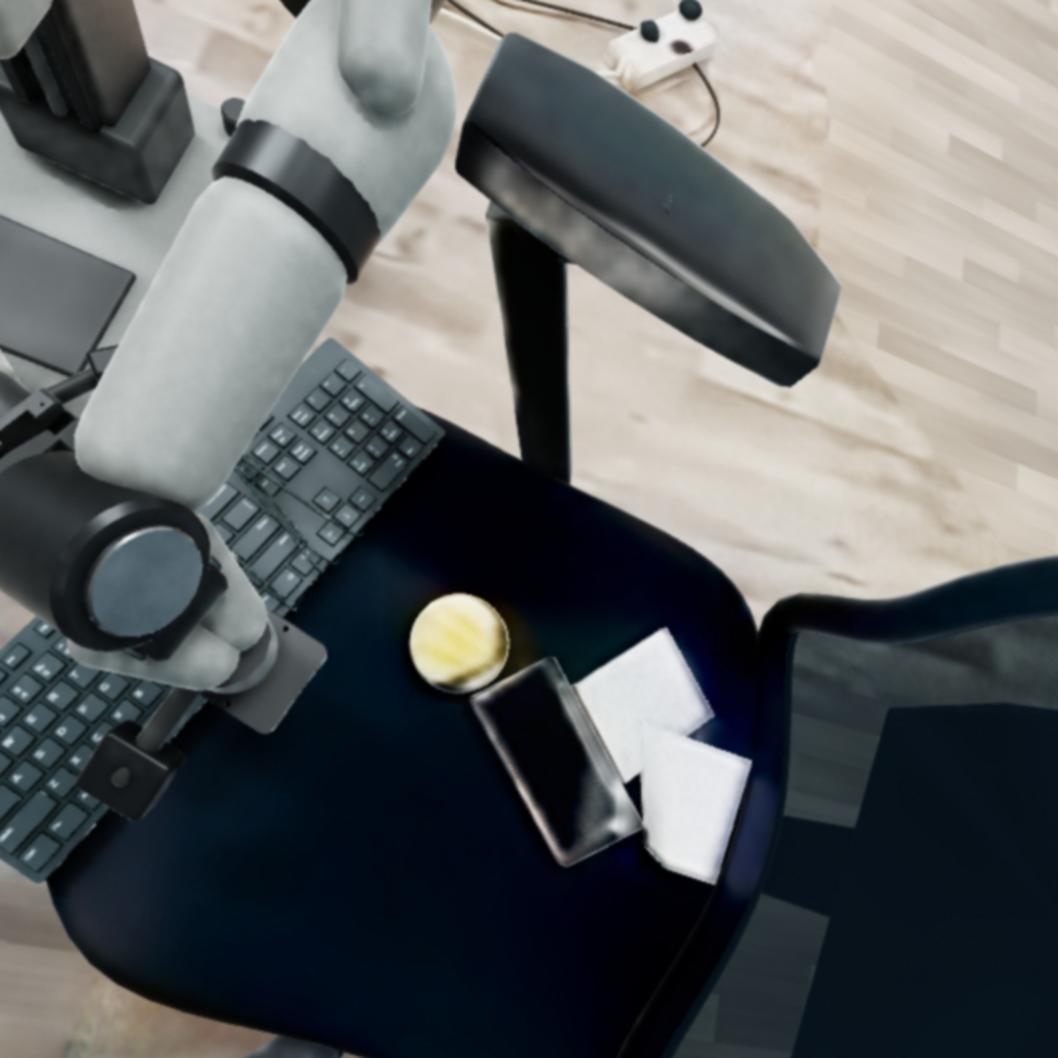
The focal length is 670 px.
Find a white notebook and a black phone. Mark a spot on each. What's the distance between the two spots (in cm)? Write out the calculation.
White notebook: pixel (625, 706), depth: about 58.8 cm
Black phone: pixel (534, 701), depth: about 55.7 cm
Gap in the image plane: about 8.1 cm
Depth gap = 58.8 - 55.7 = 3.1 cm
Straight-line distance = sqrt(gap in the image plane^2 + depth gap^2) = sqrt(8.1^2 + 3.1^2) = 8.7 cm
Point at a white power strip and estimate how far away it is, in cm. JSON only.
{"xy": [678, 31], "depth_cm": 133.4}
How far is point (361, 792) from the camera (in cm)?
52.6
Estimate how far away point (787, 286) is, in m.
0.39
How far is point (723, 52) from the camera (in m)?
1.43
